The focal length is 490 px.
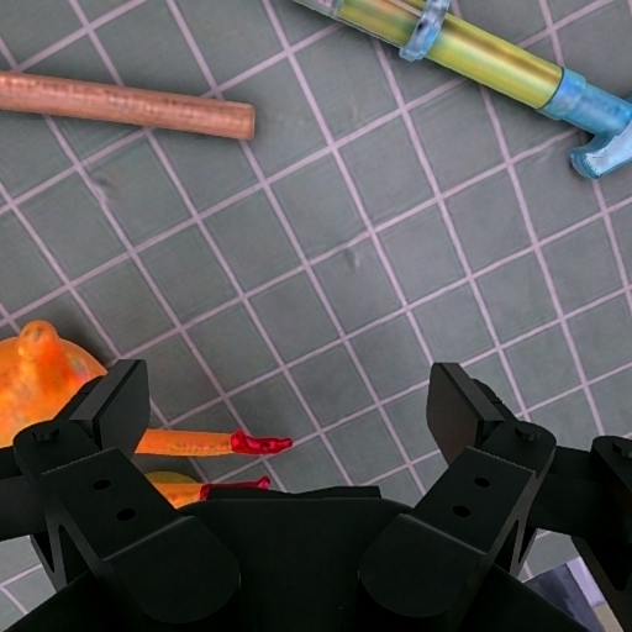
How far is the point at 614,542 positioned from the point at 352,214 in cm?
18.6

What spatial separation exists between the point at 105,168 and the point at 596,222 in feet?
0.841

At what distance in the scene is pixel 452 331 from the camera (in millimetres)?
276

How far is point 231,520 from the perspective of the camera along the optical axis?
0.079 metres

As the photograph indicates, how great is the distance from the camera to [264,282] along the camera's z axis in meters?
0.261

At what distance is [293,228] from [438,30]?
109 mm

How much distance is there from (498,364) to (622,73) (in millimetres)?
161

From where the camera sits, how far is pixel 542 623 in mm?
63

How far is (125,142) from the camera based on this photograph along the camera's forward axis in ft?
0.772

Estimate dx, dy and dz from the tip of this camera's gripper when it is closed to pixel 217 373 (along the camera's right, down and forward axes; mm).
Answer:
(-48, 12, 122)

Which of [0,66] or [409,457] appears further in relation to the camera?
[409,457]

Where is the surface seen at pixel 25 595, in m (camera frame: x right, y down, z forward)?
(-0.189, 0.182, 0.316)

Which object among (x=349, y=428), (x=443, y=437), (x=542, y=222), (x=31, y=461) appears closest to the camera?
(x=31, y=461)

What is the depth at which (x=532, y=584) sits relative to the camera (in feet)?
1.688

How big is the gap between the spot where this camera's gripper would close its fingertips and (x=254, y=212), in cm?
12.2

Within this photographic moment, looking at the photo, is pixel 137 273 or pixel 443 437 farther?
pixel 137 273

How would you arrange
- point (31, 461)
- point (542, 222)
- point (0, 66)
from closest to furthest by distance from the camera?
point (31, 461) → point (0, 66) → point (542, 222)

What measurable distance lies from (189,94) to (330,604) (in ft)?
0.748

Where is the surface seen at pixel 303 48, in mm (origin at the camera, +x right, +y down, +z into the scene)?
(-6, -125, 227)

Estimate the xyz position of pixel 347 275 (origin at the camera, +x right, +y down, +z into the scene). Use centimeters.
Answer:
(1.7, -2.2, 26.1)

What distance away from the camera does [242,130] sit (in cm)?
22.3

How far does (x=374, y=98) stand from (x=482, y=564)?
0.221 metres

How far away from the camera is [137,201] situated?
0.244 meters

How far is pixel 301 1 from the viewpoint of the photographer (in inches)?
8.12

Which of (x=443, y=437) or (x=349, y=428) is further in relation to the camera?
(x=349, y=428)

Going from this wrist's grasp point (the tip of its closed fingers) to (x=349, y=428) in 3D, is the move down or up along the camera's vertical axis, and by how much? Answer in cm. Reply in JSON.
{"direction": "down", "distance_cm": 4.7}

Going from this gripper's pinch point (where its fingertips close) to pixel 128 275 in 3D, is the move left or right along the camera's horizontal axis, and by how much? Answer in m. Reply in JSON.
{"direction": "left", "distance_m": 0.091}
